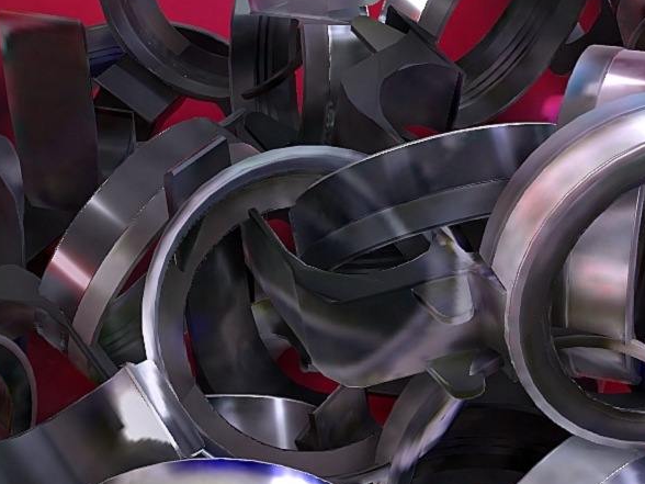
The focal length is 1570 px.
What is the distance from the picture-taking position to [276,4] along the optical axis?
15.55 inches

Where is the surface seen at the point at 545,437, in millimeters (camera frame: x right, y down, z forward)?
(52, 46, 370)

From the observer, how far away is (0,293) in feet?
1.265

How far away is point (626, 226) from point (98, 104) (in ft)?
0.731

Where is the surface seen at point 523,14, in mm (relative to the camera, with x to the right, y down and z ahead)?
(59, -67, 462)

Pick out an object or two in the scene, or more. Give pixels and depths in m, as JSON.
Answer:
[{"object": "handle ring", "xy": [508, 301], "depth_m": 0.301}]

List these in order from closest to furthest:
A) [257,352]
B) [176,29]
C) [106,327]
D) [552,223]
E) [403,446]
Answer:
[552,223]
[403,446]
[257,352]
[106,327]
[176,29]

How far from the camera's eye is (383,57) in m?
0.391

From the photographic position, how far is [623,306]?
31.1 centimetres

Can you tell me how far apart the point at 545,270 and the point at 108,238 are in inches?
4.66

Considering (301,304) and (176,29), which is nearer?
(301,304)

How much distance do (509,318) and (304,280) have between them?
0.043 metres

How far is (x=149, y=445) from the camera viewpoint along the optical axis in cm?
31.0

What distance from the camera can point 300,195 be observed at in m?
0.346

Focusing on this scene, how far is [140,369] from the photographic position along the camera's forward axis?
31.7 cm

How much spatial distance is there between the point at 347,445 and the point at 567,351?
0.059 metres

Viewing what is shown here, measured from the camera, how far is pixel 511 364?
12.16 inches

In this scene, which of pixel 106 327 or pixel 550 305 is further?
pixel 106 327
